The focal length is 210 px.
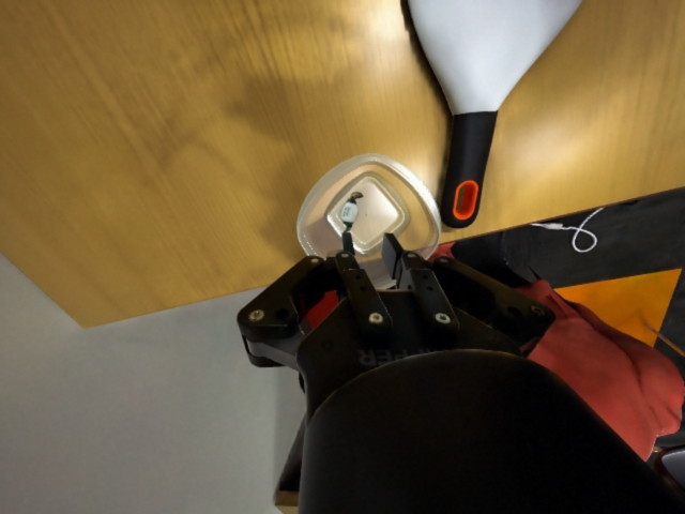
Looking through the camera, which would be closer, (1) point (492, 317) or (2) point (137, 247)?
(1) point (492, 317)

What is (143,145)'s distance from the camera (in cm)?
24.1

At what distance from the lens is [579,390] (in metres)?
0.25

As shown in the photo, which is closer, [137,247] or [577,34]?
[577,34]

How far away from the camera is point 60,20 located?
0.650 feet

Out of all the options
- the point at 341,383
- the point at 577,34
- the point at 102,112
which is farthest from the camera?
the point at 102,112

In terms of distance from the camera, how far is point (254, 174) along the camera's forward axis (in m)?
0.24

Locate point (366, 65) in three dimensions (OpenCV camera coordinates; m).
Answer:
(0.022, -0.176, 0.190)

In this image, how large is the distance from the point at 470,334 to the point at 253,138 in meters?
0.26

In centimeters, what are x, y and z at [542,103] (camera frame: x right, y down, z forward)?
(18.3, -14.1, 18.8)

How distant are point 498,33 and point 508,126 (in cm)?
7.5

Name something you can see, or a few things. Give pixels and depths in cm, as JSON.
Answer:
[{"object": "candy", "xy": [348, 215], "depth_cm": 23.4}]

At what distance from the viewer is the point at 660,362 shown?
0.796 ft

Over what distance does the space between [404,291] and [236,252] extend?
0.26m

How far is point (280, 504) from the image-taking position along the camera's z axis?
28.82 inches

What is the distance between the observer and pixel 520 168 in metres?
0.21

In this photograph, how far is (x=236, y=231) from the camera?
10.92 inches

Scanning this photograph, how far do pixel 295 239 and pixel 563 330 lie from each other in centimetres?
39.8
